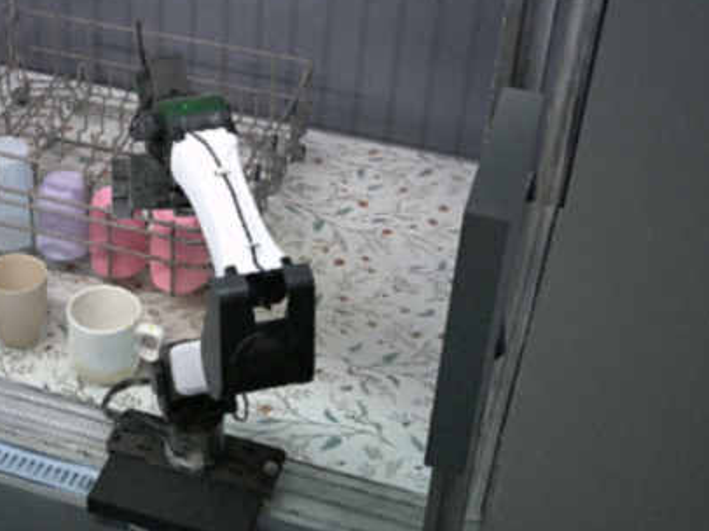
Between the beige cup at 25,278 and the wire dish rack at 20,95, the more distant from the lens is the wire dish rack.
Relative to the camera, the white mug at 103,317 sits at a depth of 1.7 m.
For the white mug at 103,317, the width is 0.1 m.
